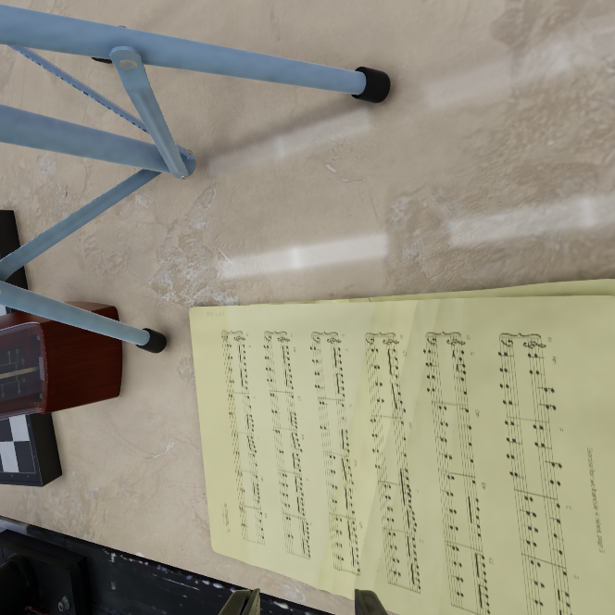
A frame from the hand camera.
Operator: Is the brown wooden metronome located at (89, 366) to the gripper's left or to its right?
Robot: Left
Operator: How far are the gripper fingertips from the yellow sheet music page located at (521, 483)? Roughly is fine.
Robot: ~18 centimetres
Operator: Across and up/down, how far is point (225, 229) from where the TCP is pointing? Roughly is fine.
Robot: 7 centimetres left / 2 centimetres up
Operator: Which way and how far, on each of its three axes, should the hand travel to reach point (592, 117)? Roughly is fine.
Robot: 15 centimetres right / 11 centimetres up / 16 centimetres forward
Operator: How much more forward travel do the fingers need to be level with the brown wooden metronome? Roughly is fine.
Robot: ~24 centimetres
Operator: would 10 centimetres of forward travel leave the gripper short of point (225, 229)
True or false?
Robot: True
